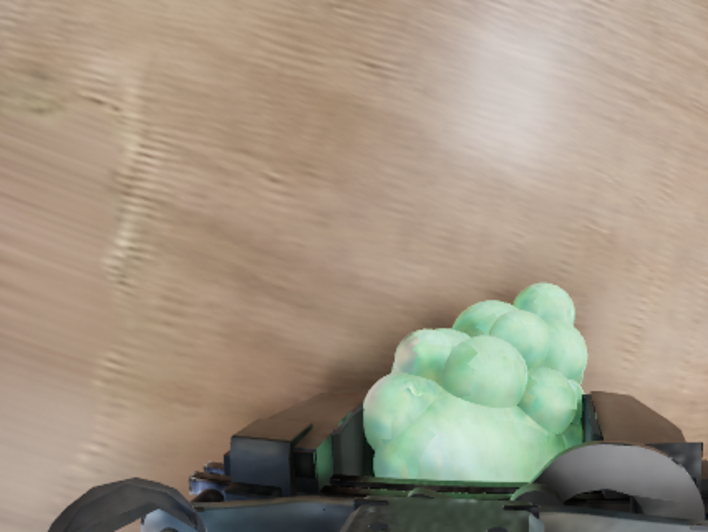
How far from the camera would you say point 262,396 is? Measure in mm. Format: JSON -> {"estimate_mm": 173}
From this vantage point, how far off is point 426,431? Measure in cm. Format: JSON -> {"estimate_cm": 14.5}
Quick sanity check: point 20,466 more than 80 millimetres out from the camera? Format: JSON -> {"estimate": true}
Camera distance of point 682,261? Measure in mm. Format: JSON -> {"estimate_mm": 203}
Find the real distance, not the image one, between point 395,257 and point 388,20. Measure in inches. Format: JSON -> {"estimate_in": 2.3}
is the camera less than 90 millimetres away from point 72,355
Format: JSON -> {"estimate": false}
